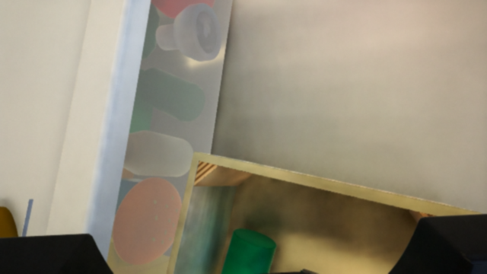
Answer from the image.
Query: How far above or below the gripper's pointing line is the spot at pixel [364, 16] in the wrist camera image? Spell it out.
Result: Up by five inches
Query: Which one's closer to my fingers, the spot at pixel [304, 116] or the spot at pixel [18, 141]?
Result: The spot at pixel [304, 116]
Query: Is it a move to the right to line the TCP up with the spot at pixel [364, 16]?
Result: Yep
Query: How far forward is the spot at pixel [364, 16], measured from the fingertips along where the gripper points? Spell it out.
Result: Four inches
